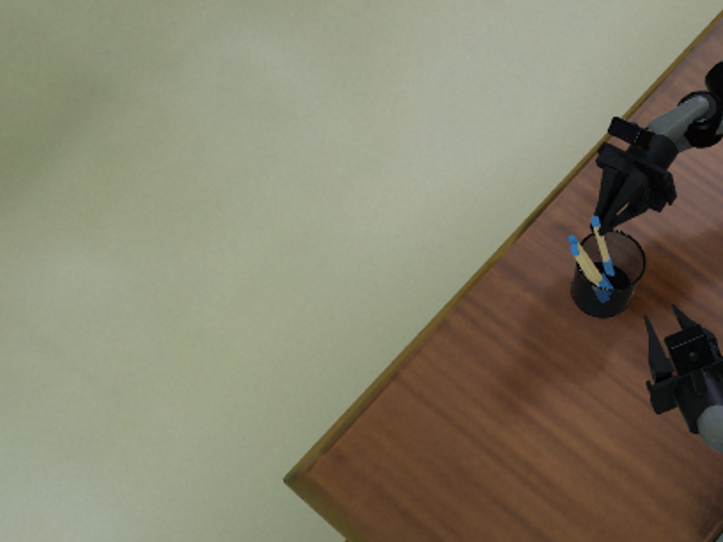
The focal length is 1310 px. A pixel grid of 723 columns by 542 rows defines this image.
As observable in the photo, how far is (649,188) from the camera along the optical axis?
65.26 inches

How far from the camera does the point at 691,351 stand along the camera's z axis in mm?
1333

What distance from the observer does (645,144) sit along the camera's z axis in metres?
1.567

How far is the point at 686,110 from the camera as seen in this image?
1613 millimetres

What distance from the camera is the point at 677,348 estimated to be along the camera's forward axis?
1.329 meters

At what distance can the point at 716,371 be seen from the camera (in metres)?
1.402

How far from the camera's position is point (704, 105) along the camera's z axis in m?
1.609

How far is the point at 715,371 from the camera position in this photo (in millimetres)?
1401
